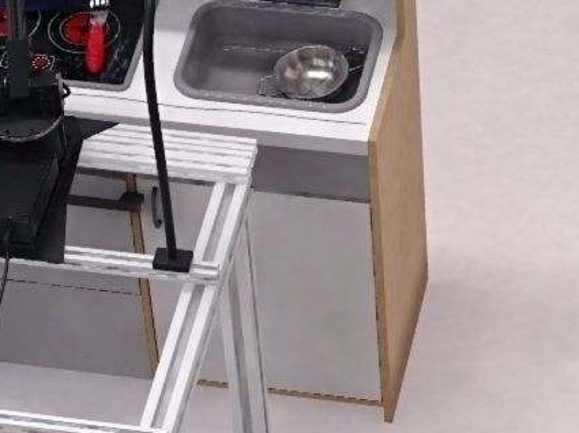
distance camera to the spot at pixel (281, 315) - 457 cm
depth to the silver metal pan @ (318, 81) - 445 cm
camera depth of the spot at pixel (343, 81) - 443 cm
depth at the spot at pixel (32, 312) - 467 cm
